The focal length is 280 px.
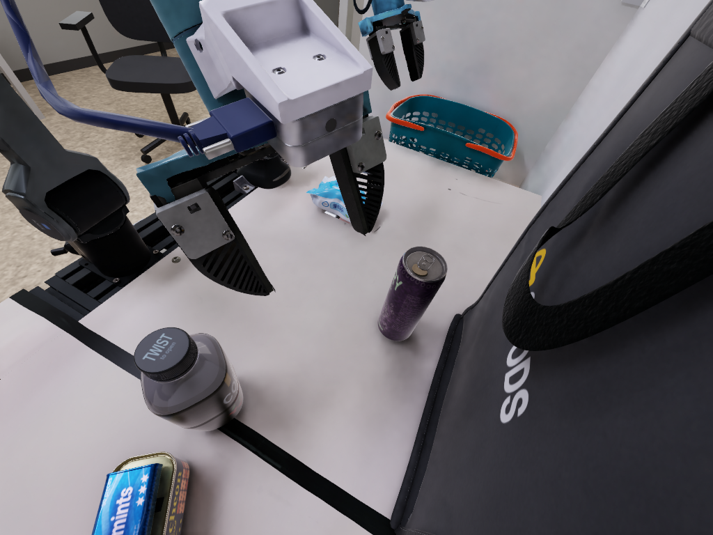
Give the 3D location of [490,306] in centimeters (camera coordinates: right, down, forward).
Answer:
(16.1, 4.7, 33.6)

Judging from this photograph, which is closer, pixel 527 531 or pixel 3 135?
pixel 527 531

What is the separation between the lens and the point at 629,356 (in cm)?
11.6

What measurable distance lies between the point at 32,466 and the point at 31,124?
359 millimetres

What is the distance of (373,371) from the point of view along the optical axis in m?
0.392

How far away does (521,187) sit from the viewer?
1.009m

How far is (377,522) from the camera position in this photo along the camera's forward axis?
29.4cm

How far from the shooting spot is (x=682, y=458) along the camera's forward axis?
0.082m

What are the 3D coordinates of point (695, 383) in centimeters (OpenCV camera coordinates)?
(10.6, 3.6, 8.7)

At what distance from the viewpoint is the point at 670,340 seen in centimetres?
10.1

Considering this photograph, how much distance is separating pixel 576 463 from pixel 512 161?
1091 mm

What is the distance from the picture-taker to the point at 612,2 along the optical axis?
0.670m

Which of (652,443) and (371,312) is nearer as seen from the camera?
(652,443)

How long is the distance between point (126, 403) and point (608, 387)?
45.0 centimetres

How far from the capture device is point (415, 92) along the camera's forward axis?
985mm

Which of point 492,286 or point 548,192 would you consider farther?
point 548,192

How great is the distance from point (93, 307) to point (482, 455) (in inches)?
20.50
